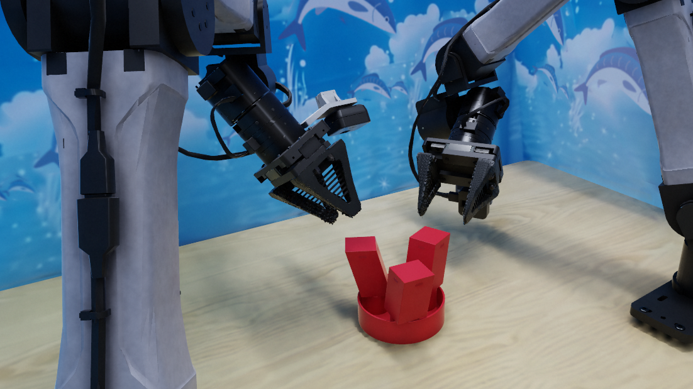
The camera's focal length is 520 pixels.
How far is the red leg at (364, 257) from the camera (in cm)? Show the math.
Physical size ≈ 7.2 cm
Opposite edges: (357, 236), (377, 296)
Size in the image = √((377 - 357)² + (296 - 236)²) = 63 px
Distance from the camera = focal length × physical size / size in the image = 520 × 7.2 / 63 = 59.4 cm
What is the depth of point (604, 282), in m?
0.67
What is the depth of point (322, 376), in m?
0.53
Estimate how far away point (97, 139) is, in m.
0.25
